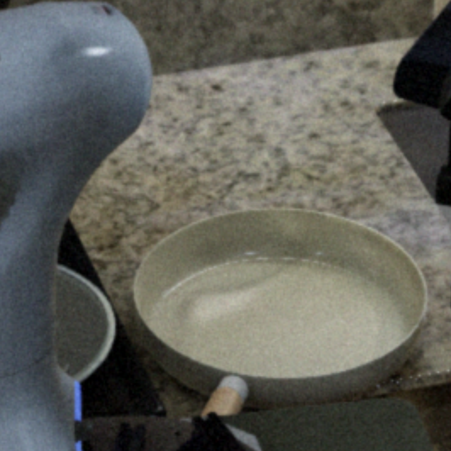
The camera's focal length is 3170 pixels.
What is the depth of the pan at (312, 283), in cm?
310.5
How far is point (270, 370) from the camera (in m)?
3.049
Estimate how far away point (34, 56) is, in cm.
209.6
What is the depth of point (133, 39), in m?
2.132
